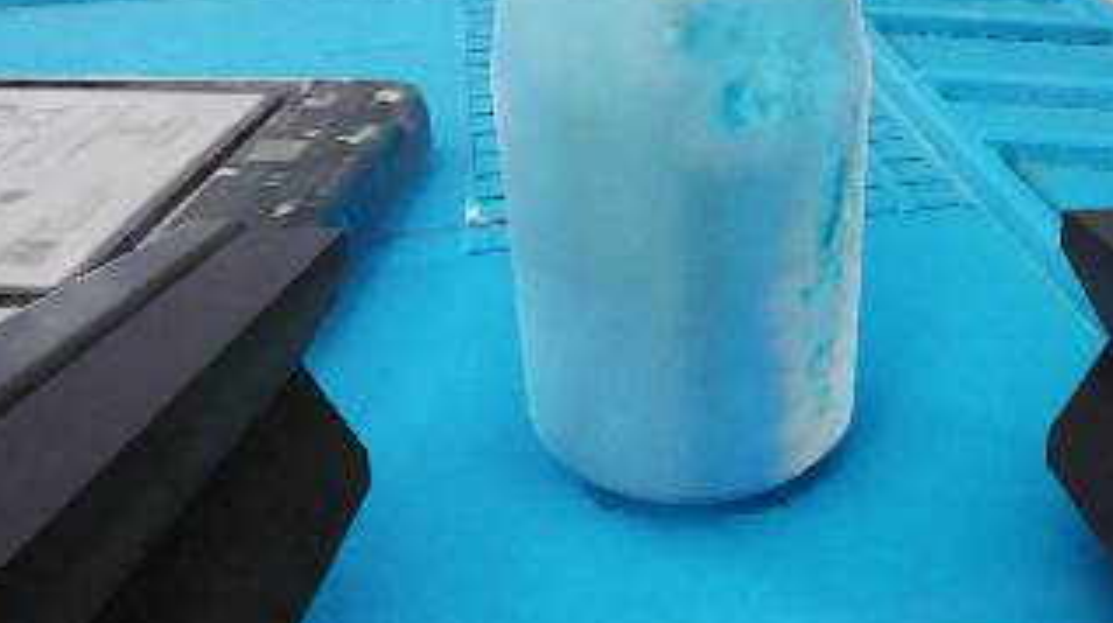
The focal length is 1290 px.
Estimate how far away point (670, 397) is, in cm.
10.8
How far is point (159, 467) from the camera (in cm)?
6.2
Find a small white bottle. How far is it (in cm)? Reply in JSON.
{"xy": [624, 92], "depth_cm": 9.6}
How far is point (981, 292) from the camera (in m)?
0.15
